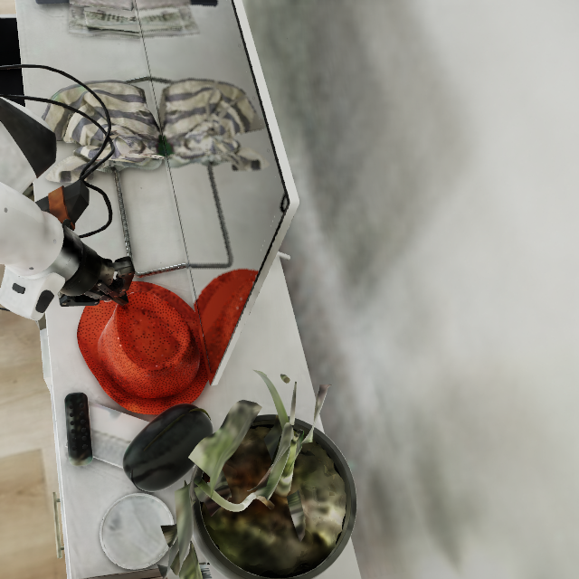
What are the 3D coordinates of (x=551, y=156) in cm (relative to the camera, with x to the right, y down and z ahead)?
(25.9, -13.2, 66.1)

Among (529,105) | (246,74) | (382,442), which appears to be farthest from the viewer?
(382,442)

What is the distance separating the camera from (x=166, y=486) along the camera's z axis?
3.482 ft

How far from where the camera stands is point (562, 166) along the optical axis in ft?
2.128

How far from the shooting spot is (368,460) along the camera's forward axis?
127.1 cm

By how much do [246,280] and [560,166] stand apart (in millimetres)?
386

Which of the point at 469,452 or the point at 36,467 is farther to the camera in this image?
the point at 36,467

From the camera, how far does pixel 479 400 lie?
0.861 m

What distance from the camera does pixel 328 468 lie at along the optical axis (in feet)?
3.129

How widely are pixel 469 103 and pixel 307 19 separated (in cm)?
52.9

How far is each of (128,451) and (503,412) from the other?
58.0 centimetres

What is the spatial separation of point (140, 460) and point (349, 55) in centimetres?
71.6

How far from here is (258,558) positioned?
34.54 inches

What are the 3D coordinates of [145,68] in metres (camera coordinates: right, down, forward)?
(-0.319, -0.489, 1.480)

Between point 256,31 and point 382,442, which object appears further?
point 256,31

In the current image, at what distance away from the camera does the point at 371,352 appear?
1.171 meters

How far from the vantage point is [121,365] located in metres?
1.106
